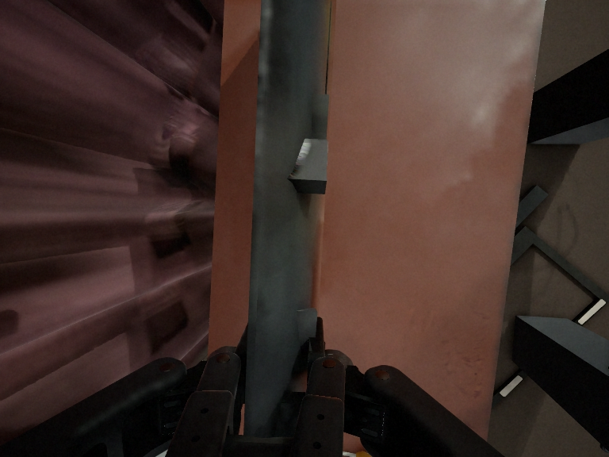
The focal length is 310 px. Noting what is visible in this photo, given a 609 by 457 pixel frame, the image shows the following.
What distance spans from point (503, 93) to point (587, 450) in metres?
1.09

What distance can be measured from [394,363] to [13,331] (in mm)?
441

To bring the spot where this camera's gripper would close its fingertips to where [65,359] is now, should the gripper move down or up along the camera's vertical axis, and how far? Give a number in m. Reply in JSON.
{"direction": "down", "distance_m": 0.097}

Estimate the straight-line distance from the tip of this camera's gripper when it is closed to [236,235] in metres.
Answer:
0.34

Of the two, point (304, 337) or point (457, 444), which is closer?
point (457, 444)

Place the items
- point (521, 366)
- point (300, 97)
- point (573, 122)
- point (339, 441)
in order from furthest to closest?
1. point (521, 366)
2. point (573, 122)
3. point (300, 97)
4. point (339, 441)

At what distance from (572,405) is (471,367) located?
1.364 feet

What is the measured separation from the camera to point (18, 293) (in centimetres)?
26.0

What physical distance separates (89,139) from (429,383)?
56.0 centimetres

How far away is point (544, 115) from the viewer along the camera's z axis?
777mm

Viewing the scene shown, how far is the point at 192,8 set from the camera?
1.420 ft

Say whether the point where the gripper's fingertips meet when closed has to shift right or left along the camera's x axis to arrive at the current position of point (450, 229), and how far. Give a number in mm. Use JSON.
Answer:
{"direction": "right", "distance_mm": 215}

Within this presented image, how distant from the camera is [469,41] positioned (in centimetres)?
41.4

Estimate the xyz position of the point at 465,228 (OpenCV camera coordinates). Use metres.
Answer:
(0.226, 0.001, 0.434)

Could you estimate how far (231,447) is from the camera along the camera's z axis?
8.0cm

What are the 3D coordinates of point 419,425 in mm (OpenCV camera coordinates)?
(32, 55, 86)

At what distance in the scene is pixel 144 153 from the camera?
0.46 metres

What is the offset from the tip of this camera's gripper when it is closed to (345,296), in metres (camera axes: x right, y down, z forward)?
(0.071, 0.047, 0.305)

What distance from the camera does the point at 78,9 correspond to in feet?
1.11

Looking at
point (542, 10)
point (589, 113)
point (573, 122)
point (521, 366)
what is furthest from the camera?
point (521, 366)

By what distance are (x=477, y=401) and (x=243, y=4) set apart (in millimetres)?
671

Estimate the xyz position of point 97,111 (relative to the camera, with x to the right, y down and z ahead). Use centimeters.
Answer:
(-23.3, -13.2, 34.8)

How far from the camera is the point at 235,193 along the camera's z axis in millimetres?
473

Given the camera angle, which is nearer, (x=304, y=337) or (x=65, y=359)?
(x=304, y=337)

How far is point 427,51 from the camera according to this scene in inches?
16.62

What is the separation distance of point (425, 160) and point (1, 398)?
1.770ft

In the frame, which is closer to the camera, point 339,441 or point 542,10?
point 339,441
